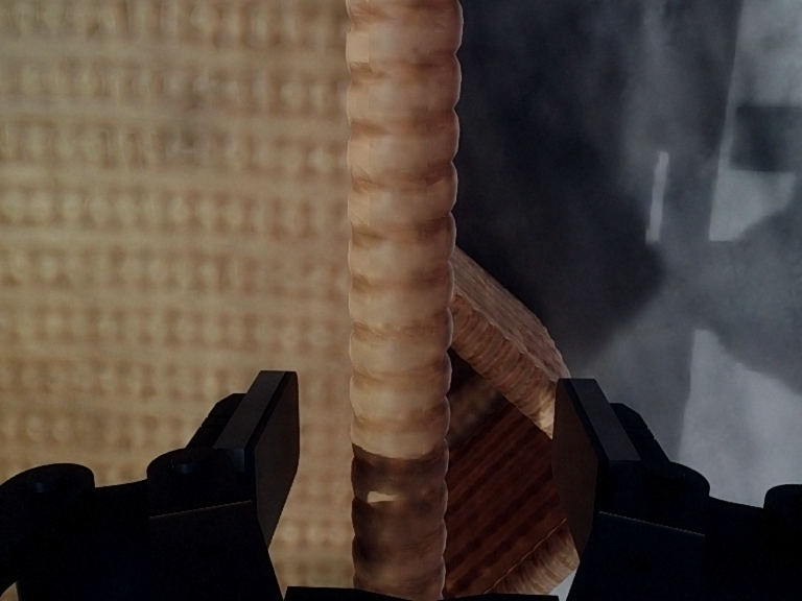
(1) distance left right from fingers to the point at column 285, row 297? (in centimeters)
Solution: 4.2 to the left
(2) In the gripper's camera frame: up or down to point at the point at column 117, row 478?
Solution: down
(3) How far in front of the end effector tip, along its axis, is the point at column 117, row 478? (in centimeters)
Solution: 7.6
